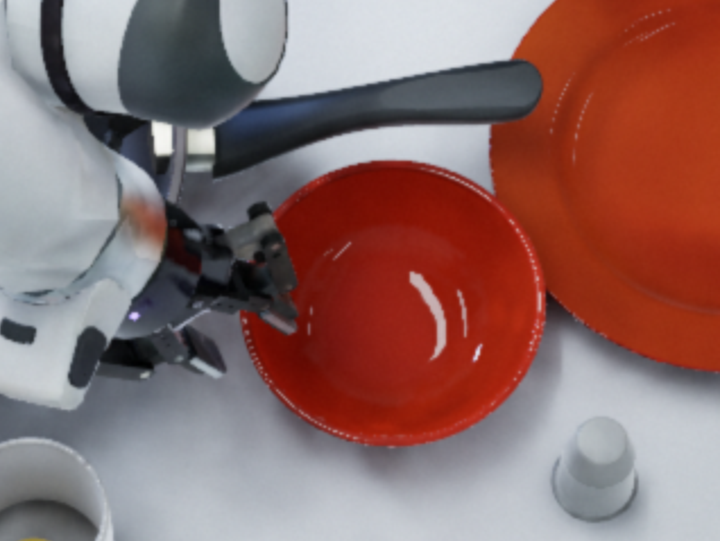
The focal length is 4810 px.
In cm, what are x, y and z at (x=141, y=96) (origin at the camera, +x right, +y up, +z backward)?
(-10.2, 8.1, -224.6)

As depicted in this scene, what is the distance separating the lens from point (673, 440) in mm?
2580

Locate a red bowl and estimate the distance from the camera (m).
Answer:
[365, 254], 2.605 m

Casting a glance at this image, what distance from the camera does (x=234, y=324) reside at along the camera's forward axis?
102.40 inches

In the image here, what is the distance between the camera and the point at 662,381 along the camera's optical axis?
8.503 feet

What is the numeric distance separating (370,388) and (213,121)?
0.352 m

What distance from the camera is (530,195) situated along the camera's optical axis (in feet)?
8.526

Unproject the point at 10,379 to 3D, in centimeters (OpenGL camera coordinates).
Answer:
(-17.1, -5.3, -234.7)

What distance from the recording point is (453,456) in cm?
257.6

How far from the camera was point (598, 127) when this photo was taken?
103.56 inches

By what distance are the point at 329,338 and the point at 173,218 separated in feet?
0.743

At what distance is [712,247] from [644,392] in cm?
8.8

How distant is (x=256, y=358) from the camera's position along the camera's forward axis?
2534mm

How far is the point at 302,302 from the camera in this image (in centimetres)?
259.2

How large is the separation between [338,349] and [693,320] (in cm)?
19.2
